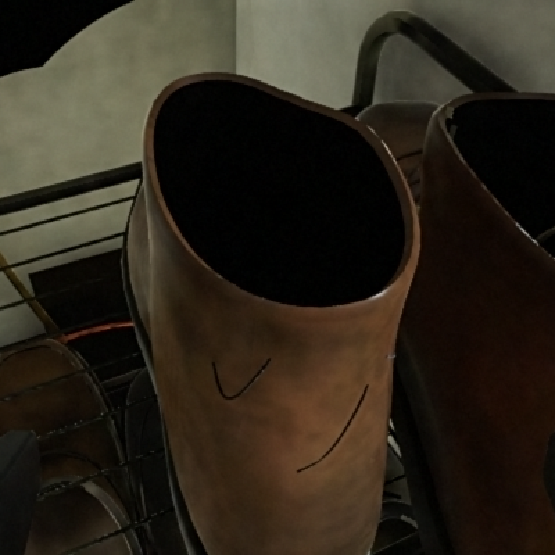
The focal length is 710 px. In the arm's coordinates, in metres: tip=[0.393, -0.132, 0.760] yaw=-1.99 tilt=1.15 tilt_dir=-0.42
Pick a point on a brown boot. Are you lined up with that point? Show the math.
Brown boot: at (308, 210)
Spot straight below the gripper: below the picture
Error right in the picture ≈ 0.015 m
Error up in the picture ≈ 0.118 m
Picture right, in the arm's axes = (cos(yaw), sin(yaw)) = (cos(-1.99), sin(-1.99)) = (-0.407, -0.913)
Picture up, in the arm's axes = (-sin(yaw), cos(yaw)) = (0.913, -0.407)
Move = error right × picture right + error up × picture up = 0.015 × (-0.407, -0.913) + 0.118 × (0.913, -0.407) = (0.102, -0.062) m
New position = tip + move = (0.393, -0.132) + (0.102, -0.062) = (0.495, -0.194) m
Distance to move = √(0.102² + (-0.062)²) = 0.119 m
Lined up (within 0.02 m)? 0.119 ≥ 0.02, so no
